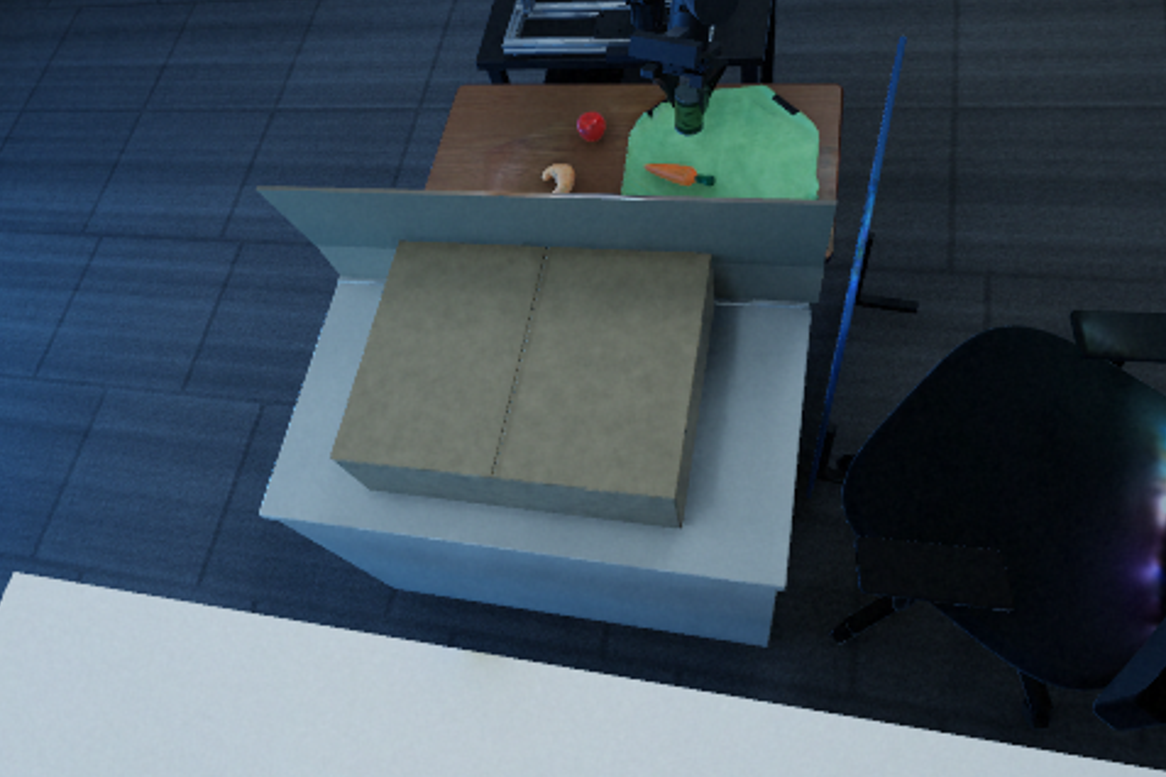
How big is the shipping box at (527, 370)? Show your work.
Real span ≈ 51.0 cm
Endpoints: (364, 350), (700, 392)
Span in the image = √((700 - 364)² + (392 - 350)²) = 339 px
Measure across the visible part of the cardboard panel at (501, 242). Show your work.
Real span ≈ 82.0 cm
Endpoints: (308, 237), (825, 251)
Span in the image = √((825 - 308)² + (251 - 237)²) = 517 px
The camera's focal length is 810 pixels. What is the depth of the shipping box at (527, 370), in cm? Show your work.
Depth = focal length · real span / span in the image = 810 · 51.0 / 339 = 121.9 cm
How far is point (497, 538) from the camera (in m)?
1.206
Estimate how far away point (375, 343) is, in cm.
122.1
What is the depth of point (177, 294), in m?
2.321
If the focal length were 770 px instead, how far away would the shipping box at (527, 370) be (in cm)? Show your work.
Depth = focal length · real span / span in the image = 770 · 51.0 / 339 = 115.8 cm
